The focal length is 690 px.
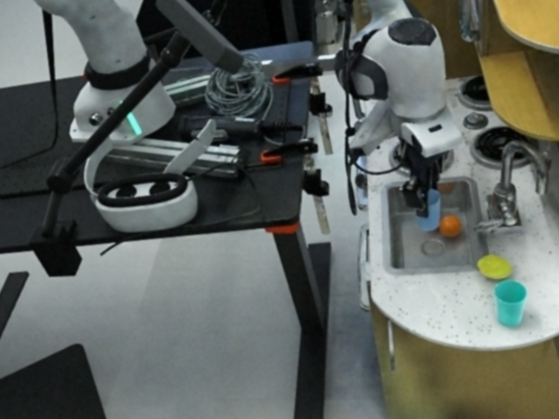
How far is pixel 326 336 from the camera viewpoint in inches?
72.24

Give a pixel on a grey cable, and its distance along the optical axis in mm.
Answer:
(259, 85), 1434 mm

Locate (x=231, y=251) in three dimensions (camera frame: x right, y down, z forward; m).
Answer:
(-0.153, 0.133, 2.188)

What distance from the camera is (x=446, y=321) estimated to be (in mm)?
1155

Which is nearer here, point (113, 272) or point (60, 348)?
point (60, 348)

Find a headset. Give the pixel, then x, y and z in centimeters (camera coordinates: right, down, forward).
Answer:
[166,200], at (-19.6, -1.6, 119.7)

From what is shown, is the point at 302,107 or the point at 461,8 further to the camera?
the point at 302,107

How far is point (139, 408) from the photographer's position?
1.815m

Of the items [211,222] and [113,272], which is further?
[113,272]

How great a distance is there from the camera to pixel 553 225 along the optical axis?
1266mm

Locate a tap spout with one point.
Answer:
(542, 179)

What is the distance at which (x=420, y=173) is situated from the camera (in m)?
1.156

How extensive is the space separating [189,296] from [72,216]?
0.797 meters

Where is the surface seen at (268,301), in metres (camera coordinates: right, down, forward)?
(-0.033, 0.269, 2.006)

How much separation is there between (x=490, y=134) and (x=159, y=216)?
0.716 m

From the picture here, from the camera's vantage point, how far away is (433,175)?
1238 millimetres

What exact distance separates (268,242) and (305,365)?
0.516 m

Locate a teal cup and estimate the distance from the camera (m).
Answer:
(505, 308), 1.090 m

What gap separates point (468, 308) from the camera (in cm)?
116.6

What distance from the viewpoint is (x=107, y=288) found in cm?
216.6

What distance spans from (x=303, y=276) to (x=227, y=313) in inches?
15.92
